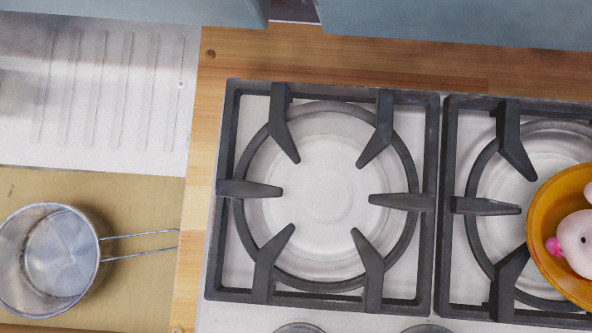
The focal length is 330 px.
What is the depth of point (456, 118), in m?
0.20
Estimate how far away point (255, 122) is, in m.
0.21
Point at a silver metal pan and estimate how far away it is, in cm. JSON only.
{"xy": [75, 245], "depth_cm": 30.7}
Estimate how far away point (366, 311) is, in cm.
18.5
